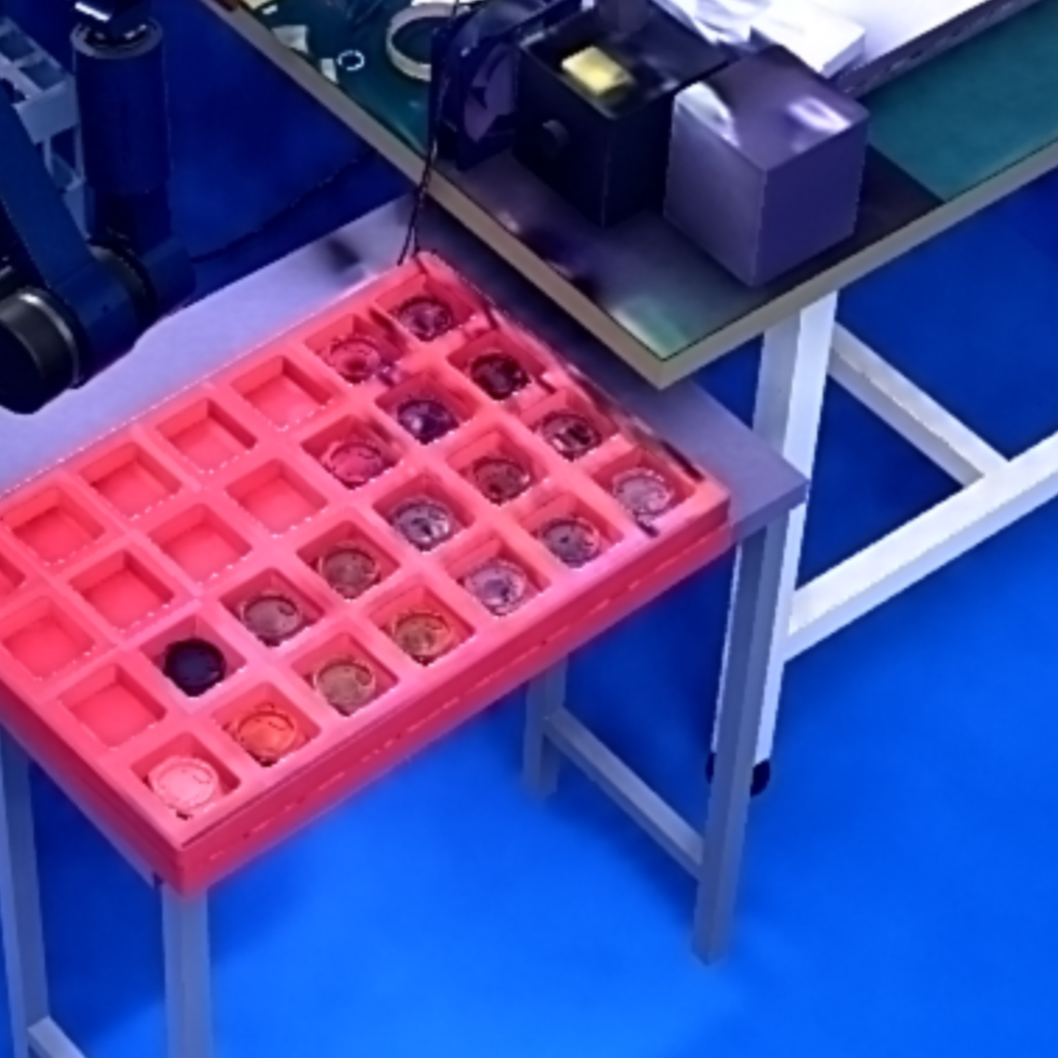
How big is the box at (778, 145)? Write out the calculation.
True size ≈ 16.3 cm
Edge pixels: (697, 245), (830, 82)
Apparent size = sqrt((830 - 697)^2 + (245 - 82)^2) = 210 px
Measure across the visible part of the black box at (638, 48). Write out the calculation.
True size ≈ 14.8 cm
Edge pixels: (518, 61), (707, 42)
Apparent size = sqrt((707 - 518)^2 + (61 - 42)^2) = 190 px
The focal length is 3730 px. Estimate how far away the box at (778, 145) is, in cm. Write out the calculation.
Depth = focal length * true size / apparent size = 3730 * 16.3 / 210 = 289.5 cm
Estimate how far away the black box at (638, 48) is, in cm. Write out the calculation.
Depth = focal length * true size / apparent size = 3730 * 14.8 / 190 = 290.5 cm
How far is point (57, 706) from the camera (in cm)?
267.5
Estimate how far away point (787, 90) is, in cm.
284.6
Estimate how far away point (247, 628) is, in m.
2.737
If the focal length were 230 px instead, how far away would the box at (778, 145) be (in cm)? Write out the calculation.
Depth = focal length * true size / apparent size = 230 * 16.3 / 210 = 17.9 cm
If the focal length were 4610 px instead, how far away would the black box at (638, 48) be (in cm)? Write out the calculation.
Depth = focal length * true size / apparent size = 4610 * 14.8 / 190 = 359.1 cm
